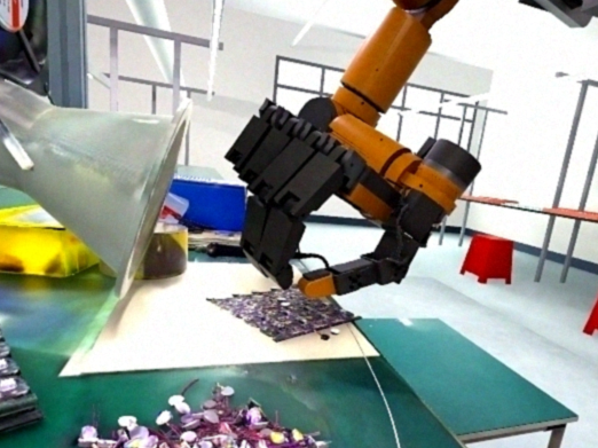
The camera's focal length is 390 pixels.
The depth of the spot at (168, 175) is 42.3 cm.
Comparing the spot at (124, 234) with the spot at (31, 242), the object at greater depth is the spot at (31, 242).
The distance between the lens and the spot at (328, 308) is 39.2 cm.
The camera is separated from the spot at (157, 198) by 42.4 cm.
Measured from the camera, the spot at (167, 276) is 45.4 cm away.
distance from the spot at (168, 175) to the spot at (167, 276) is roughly 11.3 cm
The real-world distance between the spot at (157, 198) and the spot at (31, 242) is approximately 13.1 cm.
